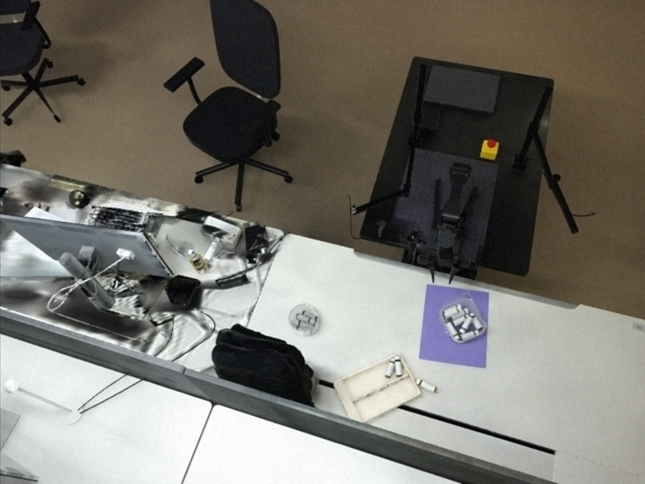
Operator: The black rectangular box at [259, 242] — depth in m? Return JSON.
Robot: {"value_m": 2.41}
Operator: what depth is the clear plastic box at [457, 320] at
[m] Return JSON.
Robot: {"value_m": 2.14}
Operator: How much distance separates the camera from the wooden tray at [382, 395] in m? Return JSON.
Robot: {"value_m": 2.09}
Operator: Nearer to camera: the surface at [272, 318], or the laptop computer at [479, 96]? Return JSON.
Robot: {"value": "surface at [272, 318]"}
